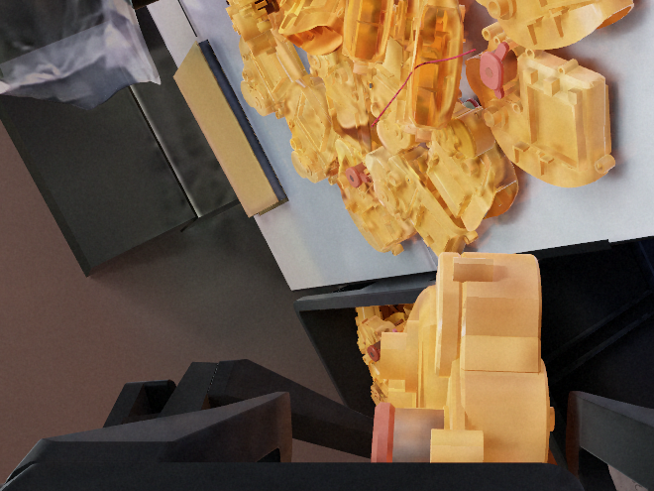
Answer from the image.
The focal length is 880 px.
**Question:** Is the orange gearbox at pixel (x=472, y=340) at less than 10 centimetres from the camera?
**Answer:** no

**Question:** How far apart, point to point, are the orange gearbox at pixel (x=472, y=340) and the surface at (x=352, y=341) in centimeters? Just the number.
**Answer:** 98.2

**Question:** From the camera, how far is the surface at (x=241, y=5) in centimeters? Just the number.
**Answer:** 65.0

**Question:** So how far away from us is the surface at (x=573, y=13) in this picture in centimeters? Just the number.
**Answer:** 41.3

